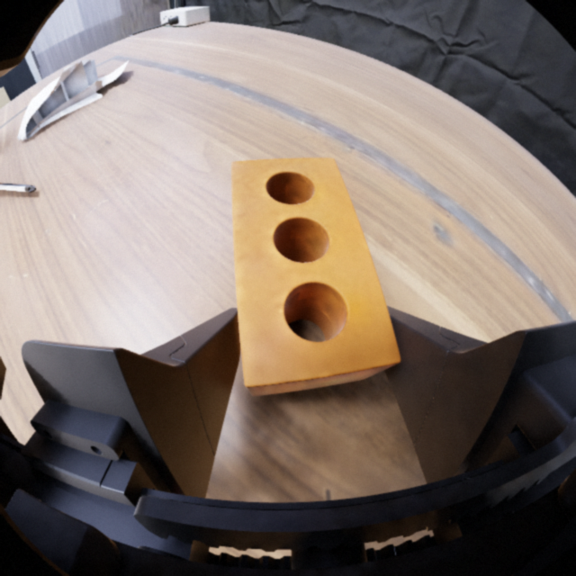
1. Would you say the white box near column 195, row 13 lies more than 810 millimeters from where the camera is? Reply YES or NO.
NO
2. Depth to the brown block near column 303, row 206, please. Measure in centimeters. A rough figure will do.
11 centimeters
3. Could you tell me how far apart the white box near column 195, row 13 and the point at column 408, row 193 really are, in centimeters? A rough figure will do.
68 centimeters
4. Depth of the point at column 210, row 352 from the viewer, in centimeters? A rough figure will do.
7 centimeters
